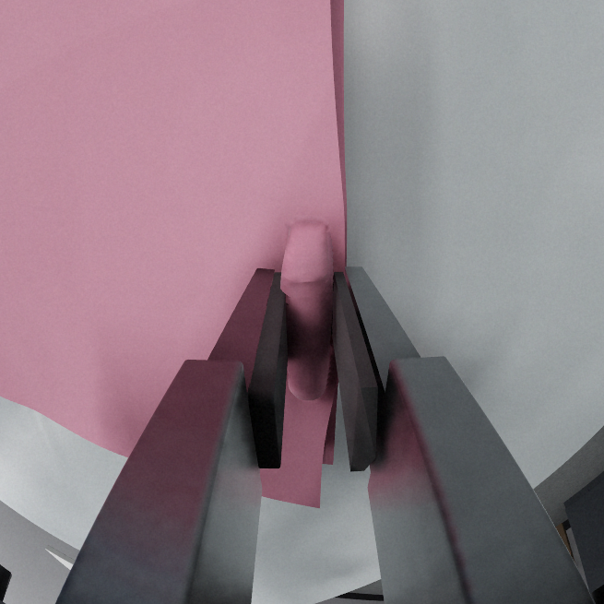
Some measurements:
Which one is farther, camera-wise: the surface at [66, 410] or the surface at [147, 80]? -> surface at [66, 410]
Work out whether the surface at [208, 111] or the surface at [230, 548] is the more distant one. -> surface at [208, 111]
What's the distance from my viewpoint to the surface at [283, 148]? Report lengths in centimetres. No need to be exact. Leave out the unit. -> 6
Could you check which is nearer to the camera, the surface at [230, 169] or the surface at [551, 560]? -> surface at [551, 560]
